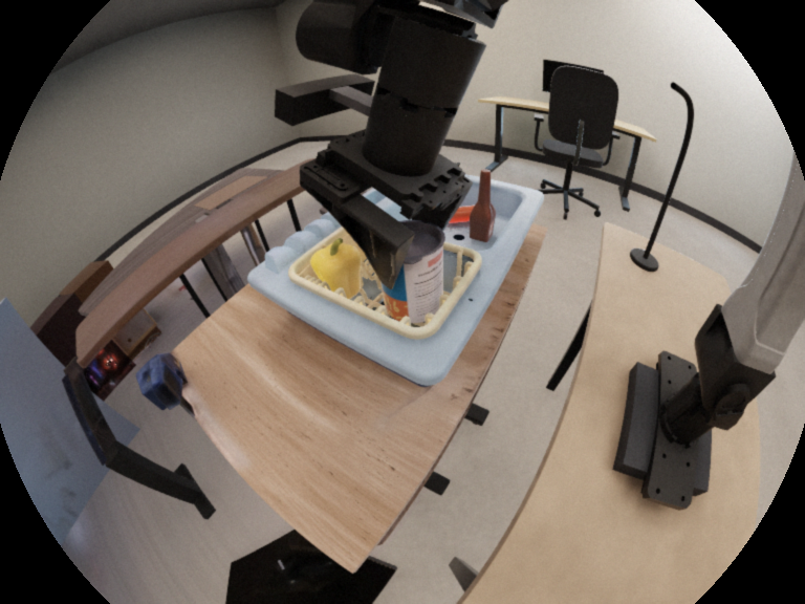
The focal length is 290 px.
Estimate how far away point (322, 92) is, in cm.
17.7
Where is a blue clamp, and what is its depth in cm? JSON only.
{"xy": [164, 375], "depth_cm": 23.4}
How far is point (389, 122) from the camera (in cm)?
15.6
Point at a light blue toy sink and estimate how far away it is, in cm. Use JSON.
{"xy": [392, 356], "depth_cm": 22.1}
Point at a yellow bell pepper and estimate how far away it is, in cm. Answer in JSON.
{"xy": [339, 268], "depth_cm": 27.3}
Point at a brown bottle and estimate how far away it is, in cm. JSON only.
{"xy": [482, 220], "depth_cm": 39.4}
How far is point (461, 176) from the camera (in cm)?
22.1
